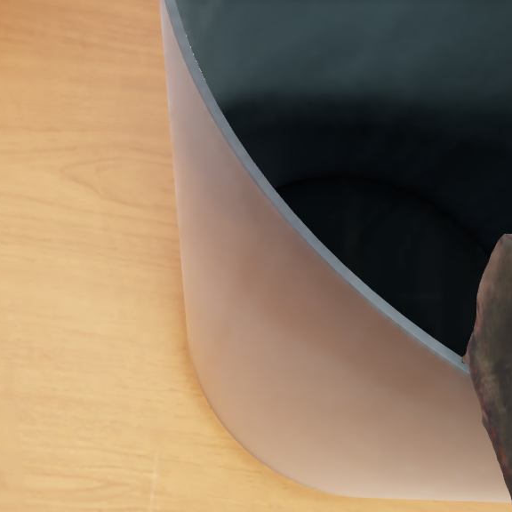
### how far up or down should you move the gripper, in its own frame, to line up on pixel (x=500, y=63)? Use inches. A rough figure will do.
Down 1 inch

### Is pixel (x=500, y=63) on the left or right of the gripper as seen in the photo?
Right

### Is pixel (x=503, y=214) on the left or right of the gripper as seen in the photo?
Right

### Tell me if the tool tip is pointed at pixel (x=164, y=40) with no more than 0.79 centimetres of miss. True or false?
False

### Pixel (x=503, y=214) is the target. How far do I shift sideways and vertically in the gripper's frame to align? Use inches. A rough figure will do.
Right 7 inches and down 5 inches

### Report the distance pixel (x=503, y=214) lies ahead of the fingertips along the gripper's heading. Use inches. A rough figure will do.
11 inches

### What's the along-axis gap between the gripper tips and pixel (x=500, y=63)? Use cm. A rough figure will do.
26 centimetres

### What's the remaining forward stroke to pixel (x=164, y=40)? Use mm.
79 millimetres

